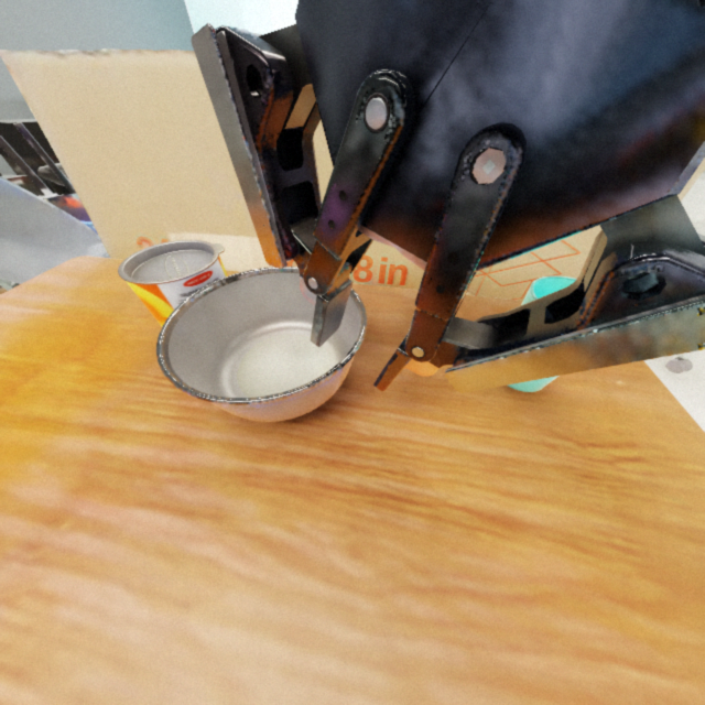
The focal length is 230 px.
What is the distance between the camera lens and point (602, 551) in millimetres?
110

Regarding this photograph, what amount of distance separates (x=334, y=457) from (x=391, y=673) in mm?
80

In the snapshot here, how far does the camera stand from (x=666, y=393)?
0.554 ft

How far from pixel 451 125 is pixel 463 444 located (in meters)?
0.147

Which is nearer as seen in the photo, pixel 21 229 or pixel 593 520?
pixel 593 520

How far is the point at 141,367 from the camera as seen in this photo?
17.8 cm

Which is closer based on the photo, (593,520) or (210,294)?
(593,520)

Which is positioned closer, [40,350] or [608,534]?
[608,534]

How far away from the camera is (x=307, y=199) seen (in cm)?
9.9

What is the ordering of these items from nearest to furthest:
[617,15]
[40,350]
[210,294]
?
1. [617,15]
2. [210,294]
3. [40,350]

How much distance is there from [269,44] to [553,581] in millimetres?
215

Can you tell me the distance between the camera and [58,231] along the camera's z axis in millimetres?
477

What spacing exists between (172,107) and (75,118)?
0.105 metres

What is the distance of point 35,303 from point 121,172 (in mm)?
158

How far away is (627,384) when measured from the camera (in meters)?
0.174

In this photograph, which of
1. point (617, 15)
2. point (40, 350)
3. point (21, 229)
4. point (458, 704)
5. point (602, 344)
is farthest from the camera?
point (21, 229)

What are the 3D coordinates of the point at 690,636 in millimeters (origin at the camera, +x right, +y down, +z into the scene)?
(134, 113, 94)

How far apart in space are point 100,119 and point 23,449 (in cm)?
29.8

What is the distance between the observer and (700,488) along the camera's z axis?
12.9 cm

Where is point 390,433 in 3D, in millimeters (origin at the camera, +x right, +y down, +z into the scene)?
(24, 51, 147)

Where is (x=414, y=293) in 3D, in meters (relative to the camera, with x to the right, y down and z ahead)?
(0.065, -0.062, 0.247)

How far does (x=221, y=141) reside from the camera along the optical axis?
0.737 feet

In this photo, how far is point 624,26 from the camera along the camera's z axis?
0.033 metres
